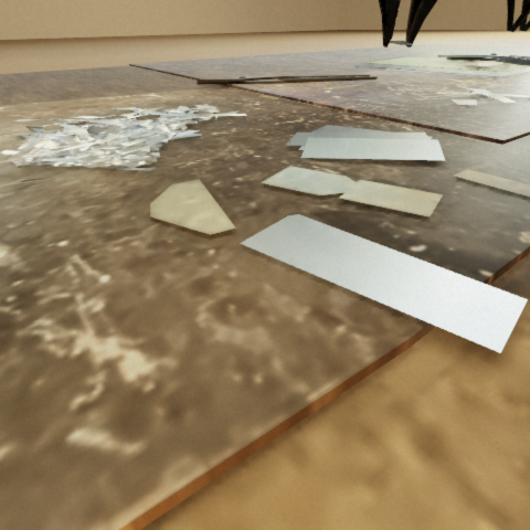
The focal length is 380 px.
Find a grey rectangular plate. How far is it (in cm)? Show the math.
Location: (384, 269)
Opposite edges: (272, 225), (514, 326)
Span in pixels = √((514 − 272)² + (326 − 225)²) = 262 px
Actual span ≈ 13.0 cm
Distance = focal length × actual span ÷ span in pixels = 380 × 13.0 ÷ 262 = 18.9 cm
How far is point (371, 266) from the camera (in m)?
0.190
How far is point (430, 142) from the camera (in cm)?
35.1
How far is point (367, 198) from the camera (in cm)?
26.4
